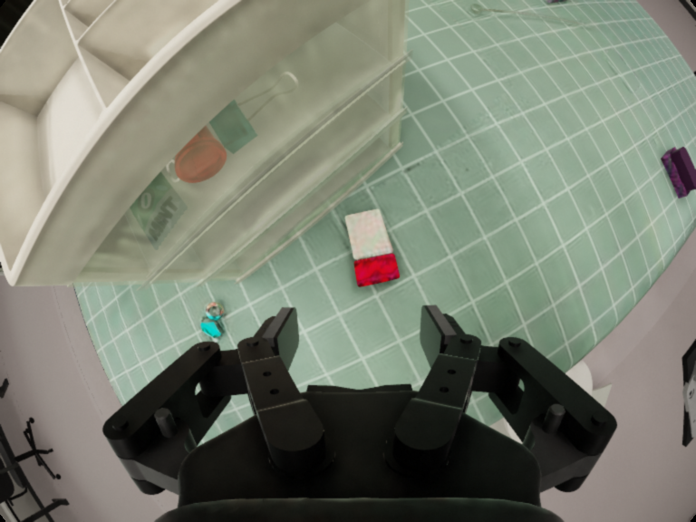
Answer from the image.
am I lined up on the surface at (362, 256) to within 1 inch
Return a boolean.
True
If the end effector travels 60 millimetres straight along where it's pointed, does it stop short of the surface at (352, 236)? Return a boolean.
True
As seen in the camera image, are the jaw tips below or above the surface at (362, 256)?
Below.
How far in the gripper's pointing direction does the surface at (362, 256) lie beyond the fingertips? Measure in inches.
4.6 inches.
